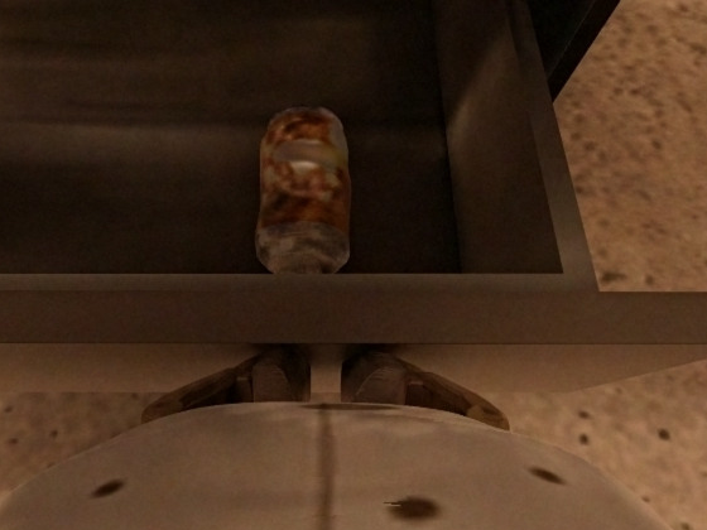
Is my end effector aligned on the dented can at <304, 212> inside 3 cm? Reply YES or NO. NO
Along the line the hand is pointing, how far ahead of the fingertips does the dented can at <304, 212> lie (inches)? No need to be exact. Approx. 3 in.
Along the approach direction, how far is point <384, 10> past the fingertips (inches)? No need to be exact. 10 in forward.
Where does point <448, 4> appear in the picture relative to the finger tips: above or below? In the picture, point <448, 4> is above the finger tips.
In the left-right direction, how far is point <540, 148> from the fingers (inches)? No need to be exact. For point <540, 148>: 4 in to the right.
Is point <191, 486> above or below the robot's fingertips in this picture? In the picture, point <191, 486> is below the robot's fingertips.
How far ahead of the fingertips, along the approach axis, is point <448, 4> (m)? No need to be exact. Still 0.19 m.
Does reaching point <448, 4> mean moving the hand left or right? Right, I think.
